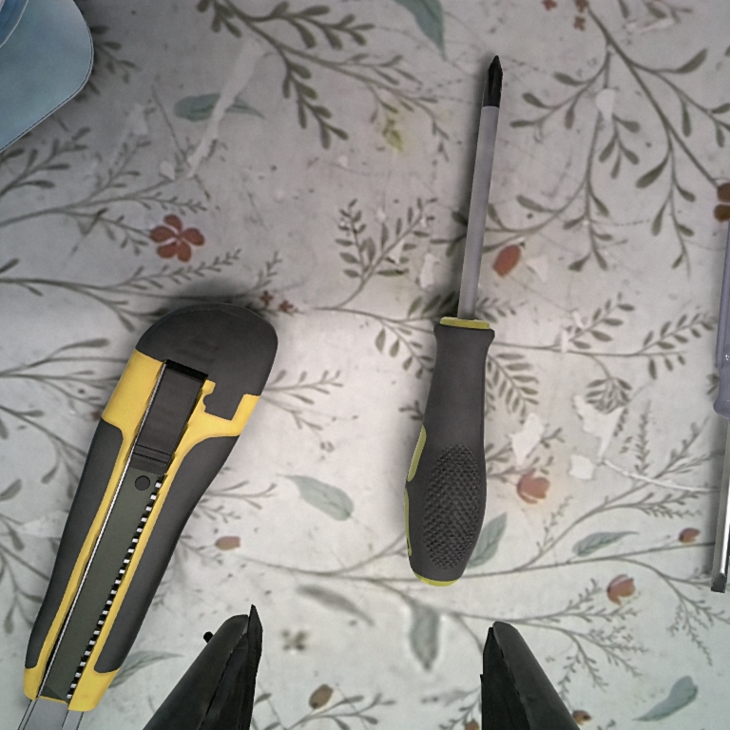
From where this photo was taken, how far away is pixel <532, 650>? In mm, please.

229

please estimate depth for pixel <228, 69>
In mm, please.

170

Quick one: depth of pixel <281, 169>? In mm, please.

178

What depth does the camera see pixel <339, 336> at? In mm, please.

192

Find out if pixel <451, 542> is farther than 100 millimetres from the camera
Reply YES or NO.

YES

